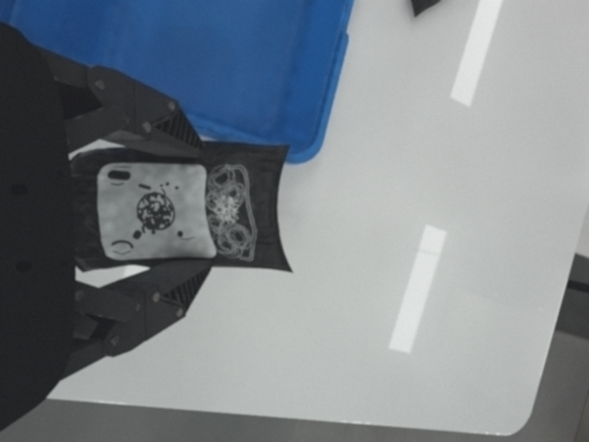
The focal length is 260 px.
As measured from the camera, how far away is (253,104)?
0.282 meters

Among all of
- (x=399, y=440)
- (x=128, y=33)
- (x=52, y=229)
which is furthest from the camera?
(x=399, y=440)

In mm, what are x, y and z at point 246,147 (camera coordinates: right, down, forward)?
(-31, -47, 168)

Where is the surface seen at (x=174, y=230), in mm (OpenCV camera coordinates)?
(-71, 6, 157)

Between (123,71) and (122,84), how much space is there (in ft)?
0.664

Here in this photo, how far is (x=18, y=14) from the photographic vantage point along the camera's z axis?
0.586 feet

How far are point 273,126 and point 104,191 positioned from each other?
0.183 metres

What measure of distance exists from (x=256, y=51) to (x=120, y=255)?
0.799 feet

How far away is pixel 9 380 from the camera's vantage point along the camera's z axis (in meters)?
0.053

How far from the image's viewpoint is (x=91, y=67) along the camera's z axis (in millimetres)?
88

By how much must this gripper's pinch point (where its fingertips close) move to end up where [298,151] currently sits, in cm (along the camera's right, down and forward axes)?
(6.6, -5.1, 4.2)

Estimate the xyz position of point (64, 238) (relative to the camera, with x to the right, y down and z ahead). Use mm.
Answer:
(-55, 4, 64)

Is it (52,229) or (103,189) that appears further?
(103,189)

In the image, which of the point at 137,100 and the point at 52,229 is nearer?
the point at 52,229

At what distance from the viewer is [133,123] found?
0.347ft

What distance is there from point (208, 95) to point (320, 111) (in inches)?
4.83

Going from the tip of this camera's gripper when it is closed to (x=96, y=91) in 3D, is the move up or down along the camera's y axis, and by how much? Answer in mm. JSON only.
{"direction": "up", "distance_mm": 35}

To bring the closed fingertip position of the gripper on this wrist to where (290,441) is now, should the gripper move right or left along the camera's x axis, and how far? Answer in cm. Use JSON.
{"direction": "right", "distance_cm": 4.4}

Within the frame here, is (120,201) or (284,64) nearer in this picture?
(120,201)

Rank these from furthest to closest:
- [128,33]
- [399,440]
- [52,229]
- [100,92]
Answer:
1. [399,440]
2. [128,33]
3. [100,92]
4. [52,229]

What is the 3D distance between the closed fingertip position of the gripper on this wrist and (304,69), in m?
0.181

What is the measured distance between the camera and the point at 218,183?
16.0cm

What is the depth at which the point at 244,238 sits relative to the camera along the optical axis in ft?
0.549

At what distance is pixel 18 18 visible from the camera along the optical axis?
0.179 m

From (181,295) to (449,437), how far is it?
1.765m

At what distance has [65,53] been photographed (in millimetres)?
213

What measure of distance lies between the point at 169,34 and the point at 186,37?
0.016 m
